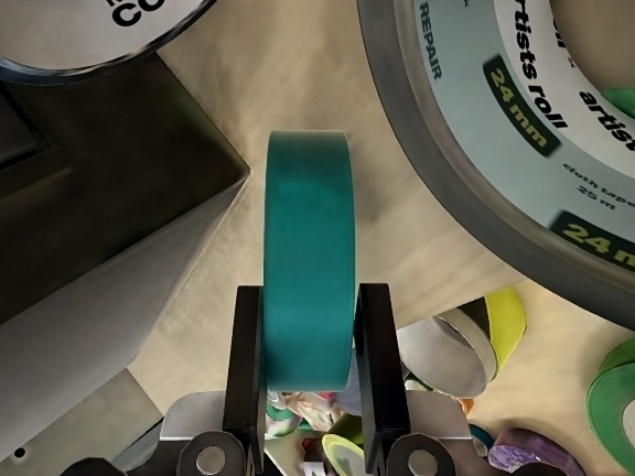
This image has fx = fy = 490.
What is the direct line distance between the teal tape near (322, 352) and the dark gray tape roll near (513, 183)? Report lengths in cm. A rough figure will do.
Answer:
Roughly 6 cm in a straight line.
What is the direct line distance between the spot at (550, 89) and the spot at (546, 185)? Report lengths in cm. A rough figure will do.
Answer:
Roughly 3 cm in a straight line.
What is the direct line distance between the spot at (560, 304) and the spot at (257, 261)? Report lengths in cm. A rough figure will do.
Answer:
Roughly 21 cm in a straight line.
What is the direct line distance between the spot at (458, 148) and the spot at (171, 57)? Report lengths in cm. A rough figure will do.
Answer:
Roughly 16 cm in a straight line.
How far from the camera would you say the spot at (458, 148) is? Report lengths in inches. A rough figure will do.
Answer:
It's about 3 in away.
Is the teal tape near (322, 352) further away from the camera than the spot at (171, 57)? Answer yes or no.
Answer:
No.
